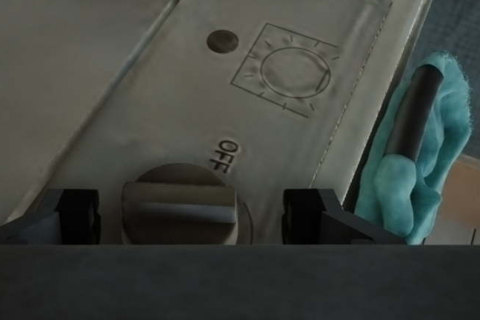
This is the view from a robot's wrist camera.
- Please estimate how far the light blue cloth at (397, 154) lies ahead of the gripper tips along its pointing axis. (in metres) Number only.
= 0.045
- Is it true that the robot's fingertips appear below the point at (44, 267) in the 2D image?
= No
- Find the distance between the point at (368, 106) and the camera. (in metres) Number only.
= 0.228
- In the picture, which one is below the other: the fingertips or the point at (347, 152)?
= The fingertips
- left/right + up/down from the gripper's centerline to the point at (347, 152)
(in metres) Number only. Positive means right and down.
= (+0.055, -0.005)
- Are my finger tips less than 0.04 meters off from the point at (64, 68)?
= No
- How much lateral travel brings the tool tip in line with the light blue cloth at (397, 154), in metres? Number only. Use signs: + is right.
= +0.077
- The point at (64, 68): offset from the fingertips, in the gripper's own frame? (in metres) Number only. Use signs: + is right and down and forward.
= (-0.049, -0.028, +0.060)
